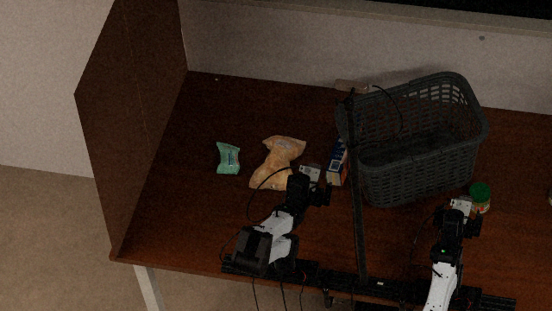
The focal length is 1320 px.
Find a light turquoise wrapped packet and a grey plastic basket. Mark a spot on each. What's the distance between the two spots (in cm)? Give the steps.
Light turquoise wrapped packet: pixel (229, 150), depth: about 433.5 cm
Grey plastic basket: pixel (436, 151), depth: about 394.8 cm
Difference across the image: about 63.2 cm
Depth difference = 433.5 - 394.8 = 38.7 cm
Total distance = sqrt(difference across the image^2 + depth difference^2) = sqrt(63.2^2 + 38.7^2) = 74.1 cm
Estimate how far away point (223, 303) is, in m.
4.896
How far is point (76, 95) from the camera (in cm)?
354.5
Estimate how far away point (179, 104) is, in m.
4.539
